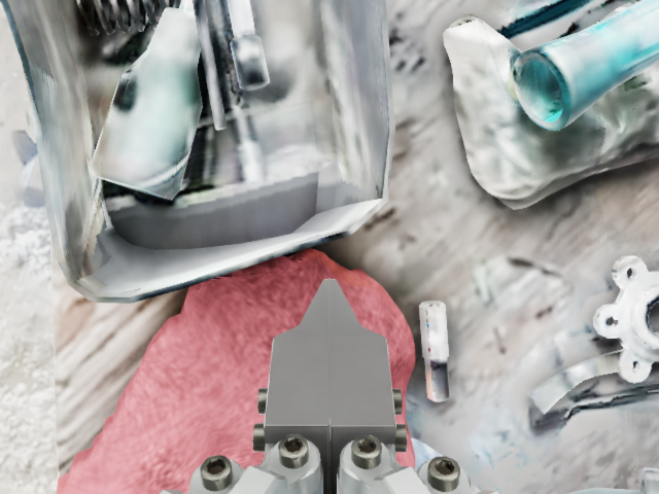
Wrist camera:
Need to know the nearer one: the small cylinder located at (436,344) or the metal rod.
the metal rod

How long is the small cylinder located at (436,344) please (cm)?
5.0 centimeters

In the real world, how wide is the small cylinder located at (436,344) (cm)?
1.3 centimeters

Is it the clutch star plate or the coil spring that's closer to the camera?
the coil spring

Order the curved grey strip and the socket wrench by distance to the camera: which is closest?
the socket wrench

Checking: how far is the socket wrench located at (255,76) from the small cylinder located at (436,344) (cm)?
15.1 centimeters

